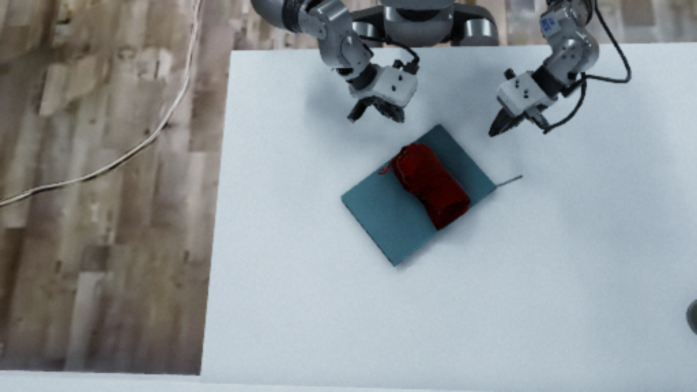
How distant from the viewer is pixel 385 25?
1.163 m

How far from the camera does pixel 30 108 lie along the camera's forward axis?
1.985 meters

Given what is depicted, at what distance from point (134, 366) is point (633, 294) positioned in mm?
1343

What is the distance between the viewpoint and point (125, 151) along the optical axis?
1916 mm

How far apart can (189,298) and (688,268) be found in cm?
129.6

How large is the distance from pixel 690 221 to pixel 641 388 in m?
0.282

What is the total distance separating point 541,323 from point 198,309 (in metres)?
1.099

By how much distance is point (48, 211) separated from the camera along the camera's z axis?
1.871 m

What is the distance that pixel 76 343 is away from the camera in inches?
68.60

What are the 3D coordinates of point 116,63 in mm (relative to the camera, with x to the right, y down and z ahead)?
(-774, -442, 2016)

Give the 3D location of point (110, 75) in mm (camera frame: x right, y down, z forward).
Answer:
(-787, -399, 2003)

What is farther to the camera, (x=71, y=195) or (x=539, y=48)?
(x=71, y=195)

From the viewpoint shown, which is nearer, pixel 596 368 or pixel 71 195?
pixel 596 368

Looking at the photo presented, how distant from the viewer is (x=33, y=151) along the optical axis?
193.7 cm

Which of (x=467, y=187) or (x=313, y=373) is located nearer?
(x=313, y=373)

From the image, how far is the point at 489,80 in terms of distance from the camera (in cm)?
107.9

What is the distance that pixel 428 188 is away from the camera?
0.979 metres
